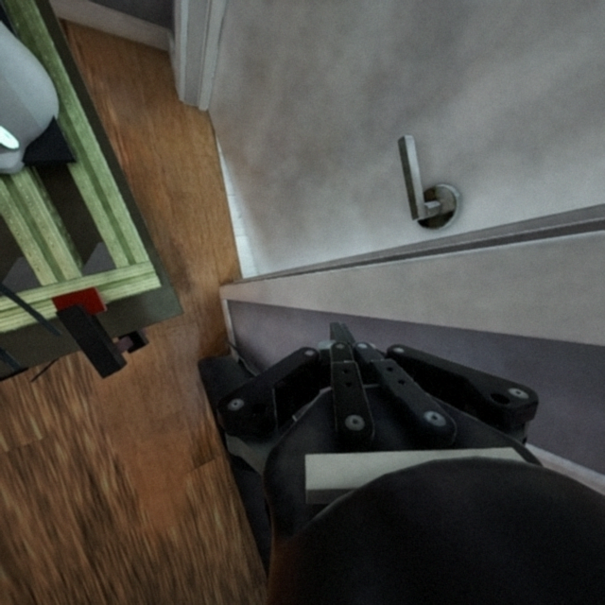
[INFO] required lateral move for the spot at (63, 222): left
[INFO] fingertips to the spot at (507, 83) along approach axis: 15.7 centimetres
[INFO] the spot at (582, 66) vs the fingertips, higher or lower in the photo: higher
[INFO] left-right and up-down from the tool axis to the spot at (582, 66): 25.3 centimetres right; 23.6 centimetres up
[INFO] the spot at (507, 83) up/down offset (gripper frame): 24.9 centimetres up
